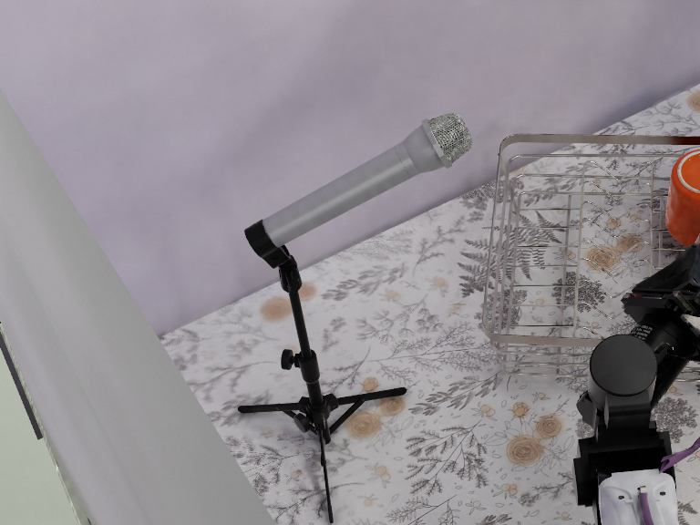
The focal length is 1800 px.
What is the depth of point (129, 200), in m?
1.957
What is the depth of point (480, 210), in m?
2.204
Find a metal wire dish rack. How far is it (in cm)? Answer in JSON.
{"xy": [548, 343], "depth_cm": 192.5}
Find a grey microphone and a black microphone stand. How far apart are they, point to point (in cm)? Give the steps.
Grey microphone: at (406, 164), depth ≈ 169.9 cm
Black microphone stand: at (262, 243), depth ≈ 172.4 cm
Difference across the image ≈ 15.5 cm
Depth difference = 172.4 − 169.9 = 2.5 cm
Total distance = √(difference across the image² + depth difference²) = √(15.5² + 2.5²) = 15.7 cm
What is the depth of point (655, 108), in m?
2.287
